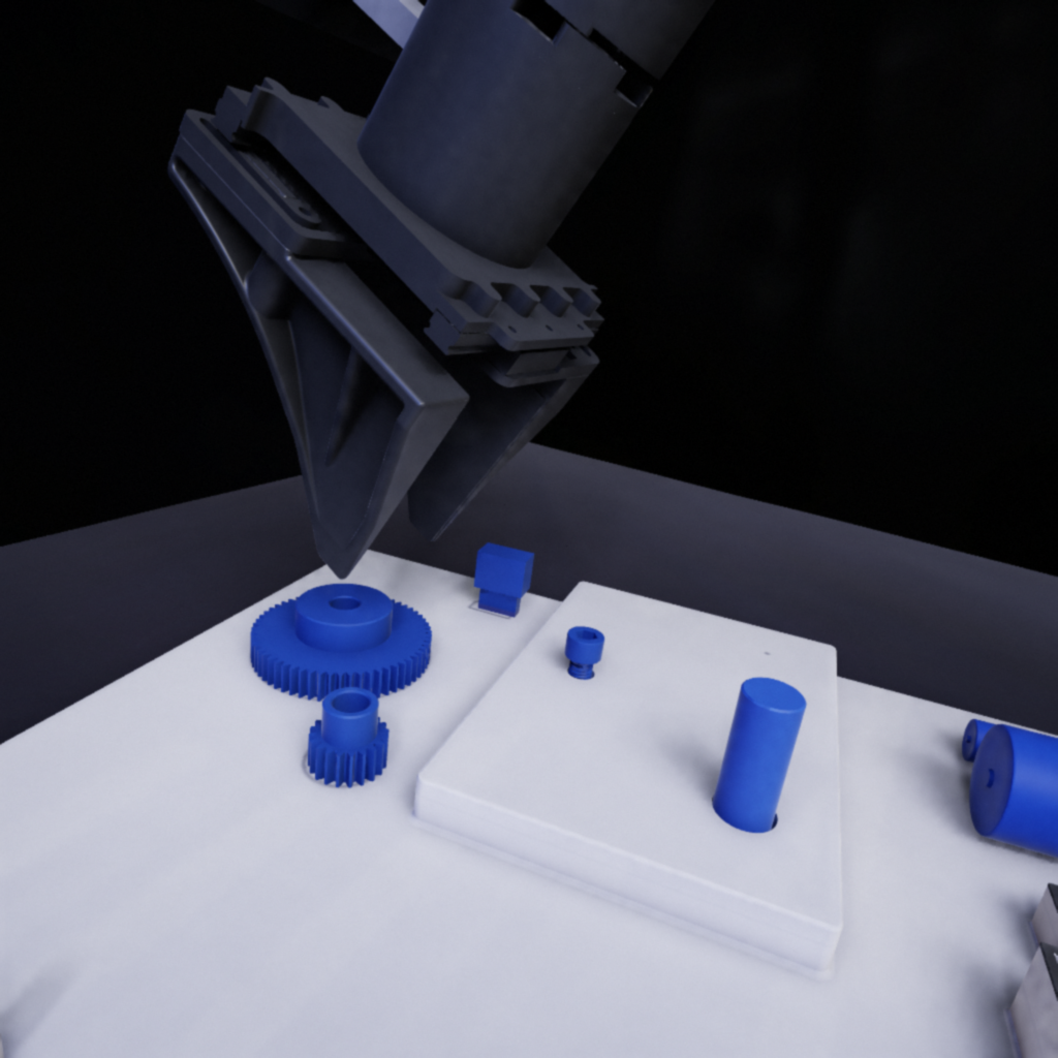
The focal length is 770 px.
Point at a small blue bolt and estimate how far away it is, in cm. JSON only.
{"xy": [581, 667], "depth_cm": 25.3}
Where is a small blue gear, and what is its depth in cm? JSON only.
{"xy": [361, 736], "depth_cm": 21.0}
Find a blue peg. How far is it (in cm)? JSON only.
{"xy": [769, 751], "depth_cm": 18.6}
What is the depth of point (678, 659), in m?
0.28
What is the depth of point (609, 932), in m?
0.18
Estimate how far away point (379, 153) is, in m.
0.19
